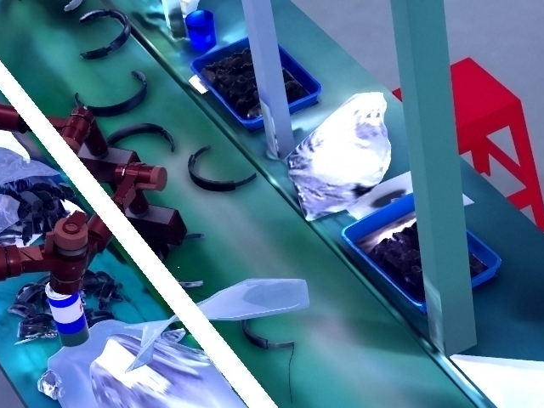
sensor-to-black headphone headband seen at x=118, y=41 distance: 5.01 m
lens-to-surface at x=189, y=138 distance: 4.70 m
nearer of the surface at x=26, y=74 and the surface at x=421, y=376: The surface at x=421, y=376
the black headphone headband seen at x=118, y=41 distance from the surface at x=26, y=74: 0.25 m
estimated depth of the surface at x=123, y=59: 5.00 m
